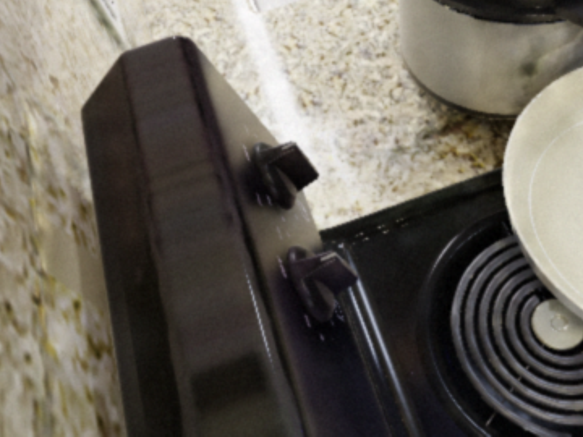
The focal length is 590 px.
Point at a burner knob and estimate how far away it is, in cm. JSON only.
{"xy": [285, 169], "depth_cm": 33.8}
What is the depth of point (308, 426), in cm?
22.4
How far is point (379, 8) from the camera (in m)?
0.78
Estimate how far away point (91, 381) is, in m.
0.28
